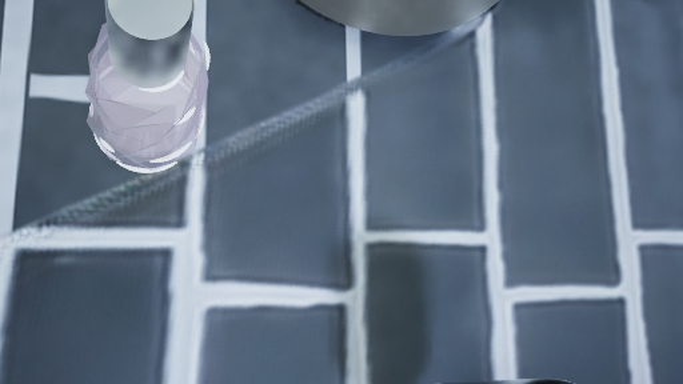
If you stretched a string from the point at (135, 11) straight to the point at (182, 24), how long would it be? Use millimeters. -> 8
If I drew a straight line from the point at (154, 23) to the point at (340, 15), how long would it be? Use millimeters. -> 75
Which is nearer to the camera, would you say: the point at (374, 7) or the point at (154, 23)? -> point at (154, 23)
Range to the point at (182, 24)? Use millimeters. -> 144
